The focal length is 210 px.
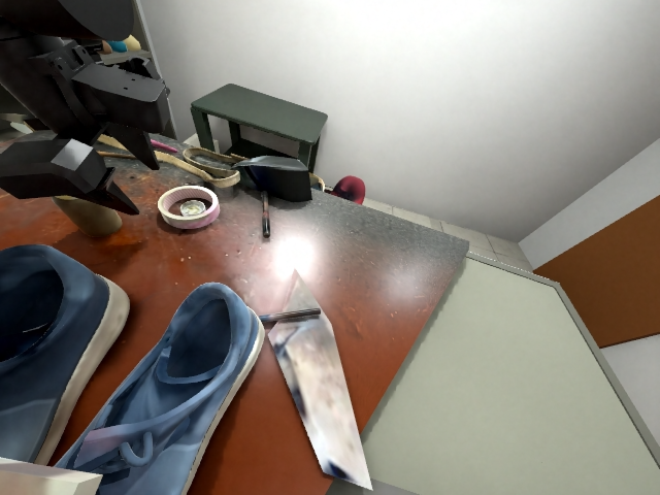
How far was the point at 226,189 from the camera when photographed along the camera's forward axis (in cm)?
46.1

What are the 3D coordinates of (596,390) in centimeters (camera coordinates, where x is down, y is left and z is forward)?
(26.5, -49.4, 39.5)

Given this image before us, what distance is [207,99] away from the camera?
62.95 inches

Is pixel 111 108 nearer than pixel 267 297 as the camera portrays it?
Yes

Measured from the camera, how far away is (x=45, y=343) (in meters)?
0.185

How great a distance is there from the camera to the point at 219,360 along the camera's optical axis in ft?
0.771

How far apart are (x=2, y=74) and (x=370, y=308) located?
44.4 centimetres

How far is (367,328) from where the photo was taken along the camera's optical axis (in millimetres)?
338

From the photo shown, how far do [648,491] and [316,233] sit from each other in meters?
0.634

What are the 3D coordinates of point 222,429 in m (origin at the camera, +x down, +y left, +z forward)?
(0.197, 0.117, 0.231)

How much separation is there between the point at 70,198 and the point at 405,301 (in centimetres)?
51.5

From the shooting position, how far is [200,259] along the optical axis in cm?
34.7

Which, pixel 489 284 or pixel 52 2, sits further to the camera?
pixel 489 284

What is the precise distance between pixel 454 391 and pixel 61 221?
67.3cm

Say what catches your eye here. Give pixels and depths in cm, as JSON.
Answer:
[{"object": "blue sneaker", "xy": [168, 426], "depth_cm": 15.3}, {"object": "white tape roll", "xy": [202, 191], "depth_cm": 41.4}, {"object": "long beige cord", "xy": [235, 178], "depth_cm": 43.5}, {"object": "black marker pen", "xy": [265, 200], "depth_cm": 44.8}]

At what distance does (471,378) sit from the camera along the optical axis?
0.355 m

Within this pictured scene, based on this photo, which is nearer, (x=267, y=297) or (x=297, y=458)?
(x=297, y=458)

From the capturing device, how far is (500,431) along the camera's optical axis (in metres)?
0.314
